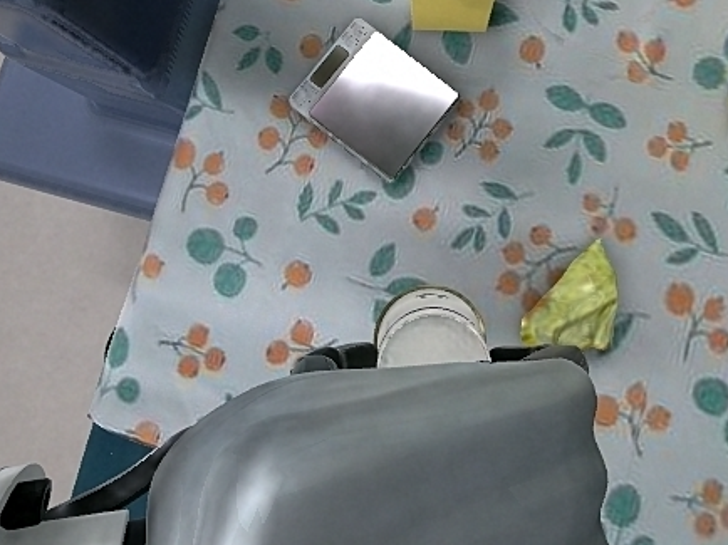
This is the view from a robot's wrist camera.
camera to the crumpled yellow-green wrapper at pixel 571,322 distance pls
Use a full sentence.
The crumpled yellow-green wrapper at pixel 571,322 appears at a camera distance of 30.7 cm.

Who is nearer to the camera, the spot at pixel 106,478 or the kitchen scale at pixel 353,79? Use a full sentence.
Between the spot at pixel 106,478 and the kitchen scale at pixel 353,79, the one closer to the camera is the kitchen scale at pixel 353,79.

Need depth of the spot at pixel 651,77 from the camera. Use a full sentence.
Seen from the camera, the spot at pixel 651,77 lies at a depth of 31.4 cm.

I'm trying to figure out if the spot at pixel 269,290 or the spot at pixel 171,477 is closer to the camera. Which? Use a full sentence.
Comparing how far the spot at pixel 269,290 and the spot at pixel 171,477 are from the camera, the nearer is the spot at pixel 171,477.

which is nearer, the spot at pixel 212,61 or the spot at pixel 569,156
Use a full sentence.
Comparing the spot at pixel 212,61 with the spot at pixel 569,156, the nearer to the camera is the spot at pixel 569,156.

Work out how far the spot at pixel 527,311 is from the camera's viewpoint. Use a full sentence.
From the lens, the spot at pixel 527,311 is about 34.0 cm away.

